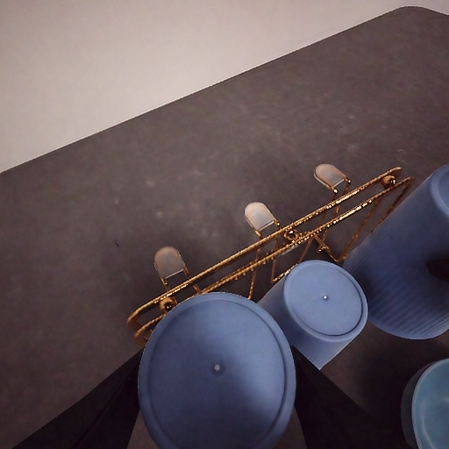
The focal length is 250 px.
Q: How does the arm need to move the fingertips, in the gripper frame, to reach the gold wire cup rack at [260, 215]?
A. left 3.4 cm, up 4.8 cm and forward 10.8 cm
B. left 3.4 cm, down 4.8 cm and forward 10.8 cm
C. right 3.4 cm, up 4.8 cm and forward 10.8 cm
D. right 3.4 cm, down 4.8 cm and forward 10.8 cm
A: C.
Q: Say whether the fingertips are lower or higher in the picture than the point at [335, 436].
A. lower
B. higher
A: B.
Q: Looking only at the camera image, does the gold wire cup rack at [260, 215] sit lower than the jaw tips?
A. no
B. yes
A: A.
